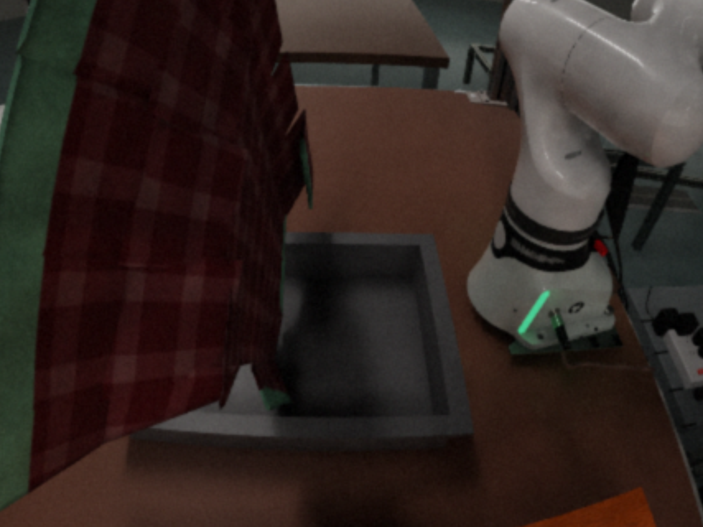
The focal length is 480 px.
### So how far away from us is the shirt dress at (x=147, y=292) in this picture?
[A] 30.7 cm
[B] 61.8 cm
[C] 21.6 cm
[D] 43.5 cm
[C] 21.6 cm

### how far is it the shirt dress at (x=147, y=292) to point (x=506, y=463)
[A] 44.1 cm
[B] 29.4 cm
[A] 44.1 cm

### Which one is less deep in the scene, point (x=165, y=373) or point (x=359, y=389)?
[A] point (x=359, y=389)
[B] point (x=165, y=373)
[B] point (x=165, y=373)

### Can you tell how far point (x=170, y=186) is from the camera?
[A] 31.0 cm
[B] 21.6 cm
[B] 21.6 cm

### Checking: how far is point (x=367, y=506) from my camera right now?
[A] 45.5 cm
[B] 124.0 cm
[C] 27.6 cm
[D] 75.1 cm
[A] 45.5 cm

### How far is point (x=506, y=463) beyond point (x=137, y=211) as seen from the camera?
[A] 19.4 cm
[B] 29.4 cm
[B] 29.4 cm

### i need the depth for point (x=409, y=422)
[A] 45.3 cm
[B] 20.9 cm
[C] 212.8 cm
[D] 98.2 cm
[A] 45.3 cm

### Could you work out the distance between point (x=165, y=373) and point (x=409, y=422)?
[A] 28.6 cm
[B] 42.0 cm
[A] 28.6 cm

